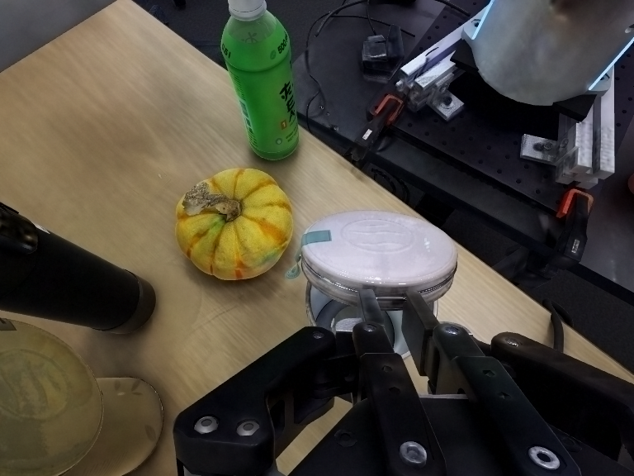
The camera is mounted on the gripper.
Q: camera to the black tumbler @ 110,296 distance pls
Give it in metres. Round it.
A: ~0.31 metres
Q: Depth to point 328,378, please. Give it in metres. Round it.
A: ~0.12 metres
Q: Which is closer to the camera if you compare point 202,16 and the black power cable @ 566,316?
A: The black power cable @ 566,316
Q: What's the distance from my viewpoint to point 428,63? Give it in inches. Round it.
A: ~17 inches
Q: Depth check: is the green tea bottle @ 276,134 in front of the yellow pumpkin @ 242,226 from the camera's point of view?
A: No
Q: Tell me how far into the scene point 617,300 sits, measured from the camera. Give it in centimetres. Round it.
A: ~110 centimetres
